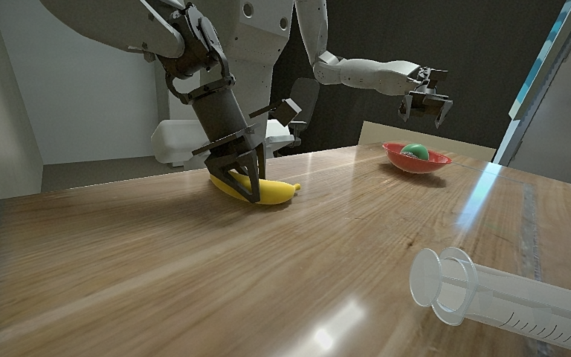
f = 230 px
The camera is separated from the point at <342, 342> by 18 cm.
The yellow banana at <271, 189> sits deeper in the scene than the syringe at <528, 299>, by 15 cm.
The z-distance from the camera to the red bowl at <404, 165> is 56 cm.
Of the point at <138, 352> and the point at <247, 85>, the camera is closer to the point at <138, 352>.
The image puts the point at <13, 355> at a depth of 14 cm.
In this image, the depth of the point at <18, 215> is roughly 25 cm.
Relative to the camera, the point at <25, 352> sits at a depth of 14 cm.
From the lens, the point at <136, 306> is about 18 cm away.
